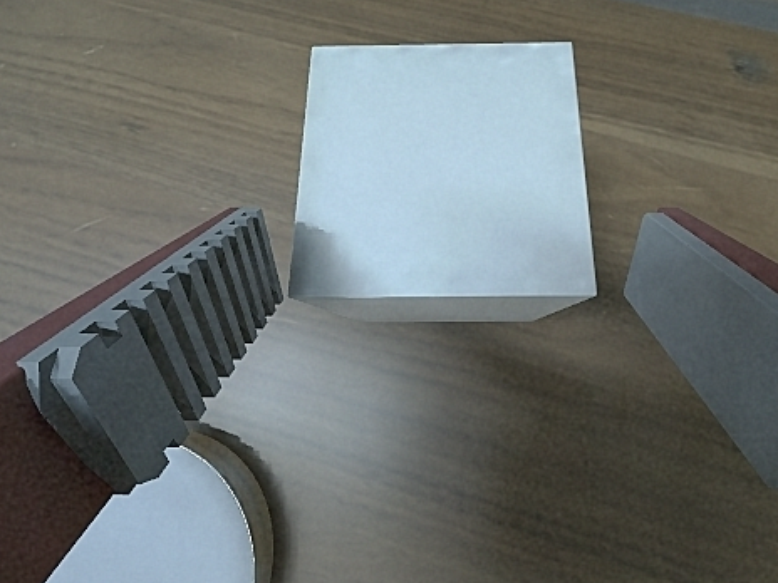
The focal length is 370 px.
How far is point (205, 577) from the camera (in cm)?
12.3
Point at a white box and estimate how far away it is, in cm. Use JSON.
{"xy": [408, 220], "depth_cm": 8.4}
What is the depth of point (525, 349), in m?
0.141
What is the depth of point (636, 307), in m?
0.072
